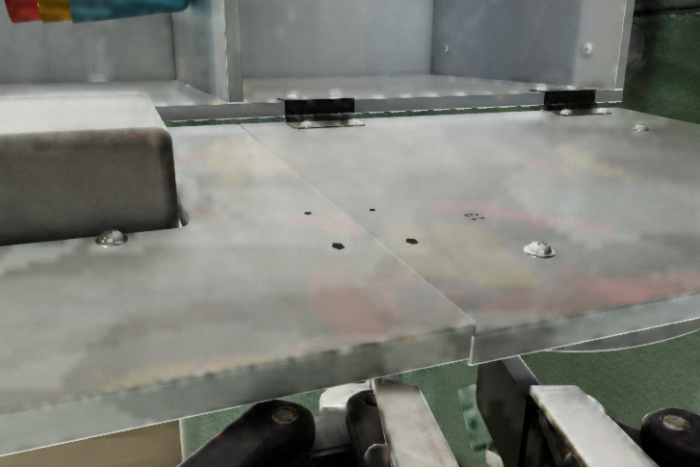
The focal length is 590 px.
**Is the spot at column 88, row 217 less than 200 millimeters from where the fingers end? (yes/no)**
Yes.

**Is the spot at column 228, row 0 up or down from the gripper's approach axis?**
Up.

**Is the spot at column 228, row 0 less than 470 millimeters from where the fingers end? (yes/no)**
Yes.

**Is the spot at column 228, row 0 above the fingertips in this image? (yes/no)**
Yes.

